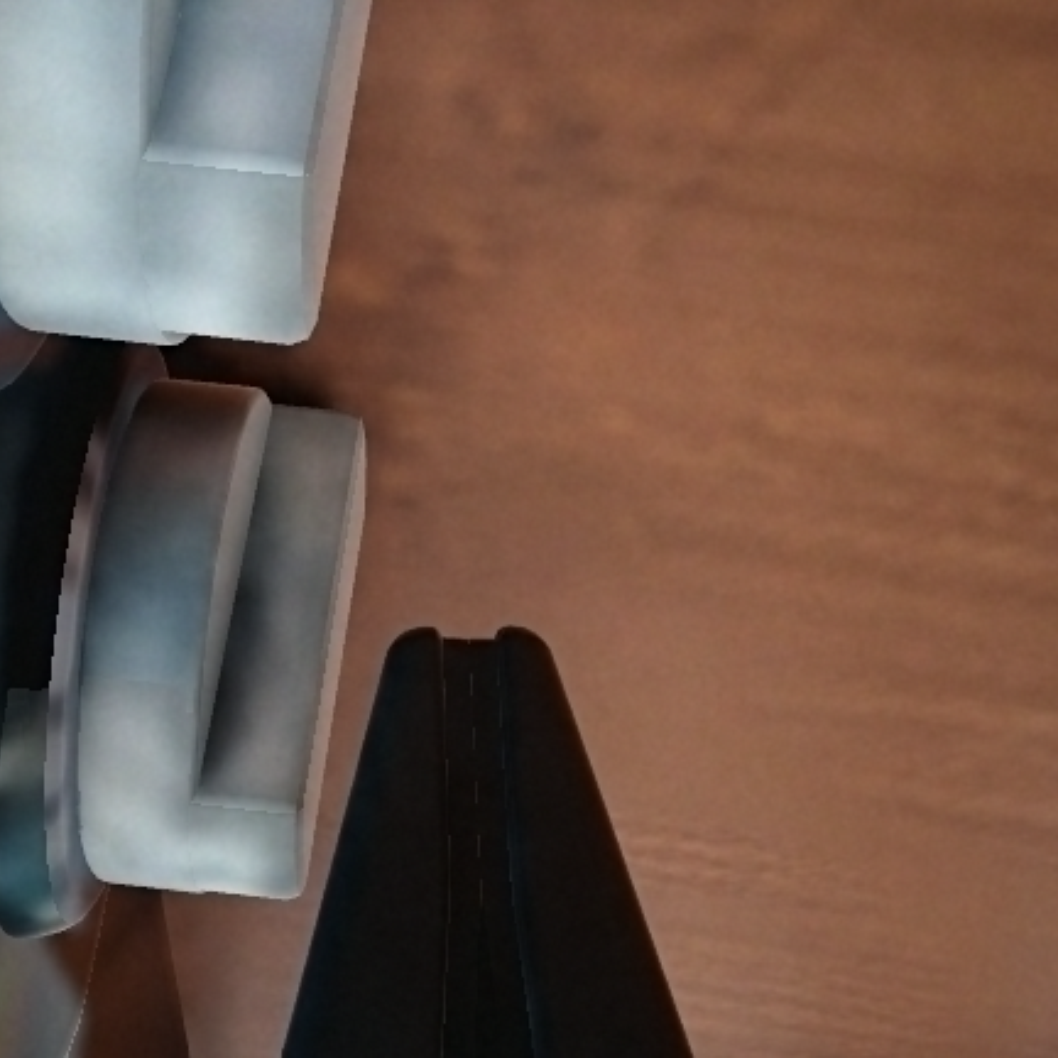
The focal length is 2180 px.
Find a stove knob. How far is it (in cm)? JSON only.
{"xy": [243, 694], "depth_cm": 11.4}
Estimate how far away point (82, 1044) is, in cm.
15.7
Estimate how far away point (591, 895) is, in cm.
7.4
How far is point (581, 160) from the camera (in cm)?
11.2
